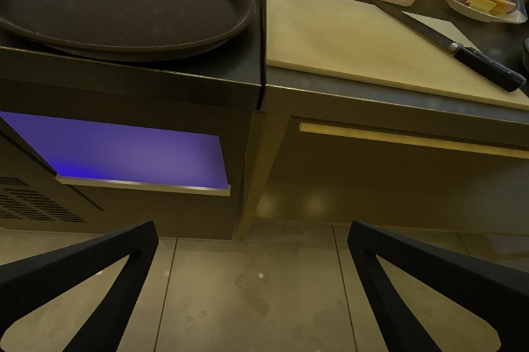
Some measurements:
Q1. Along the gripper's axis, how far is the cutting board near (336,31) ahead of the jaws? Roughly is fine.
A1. Approximately 0.34 m.

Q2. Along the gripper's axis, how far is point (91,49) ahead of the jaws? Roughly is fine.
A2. Approximately 0.15 m.

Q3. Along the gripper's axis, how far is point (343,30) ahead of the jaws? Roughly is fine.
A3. Approximately 0.35 m.

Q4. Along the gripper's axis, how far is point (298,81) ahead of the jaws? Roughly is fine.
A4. Approximately 0.22 m.

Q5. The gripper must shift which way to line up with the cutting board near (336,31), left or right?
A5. Right.

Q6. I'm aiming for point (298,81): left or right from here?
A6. Right.

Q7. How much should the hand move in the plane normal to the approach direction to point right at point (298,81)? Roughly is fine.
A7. Right: 0.06 m and up: 0.08 m.

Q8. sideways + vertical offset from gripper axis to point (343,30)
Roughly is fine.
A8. Right: 0.16 m and up: 0.16 m.

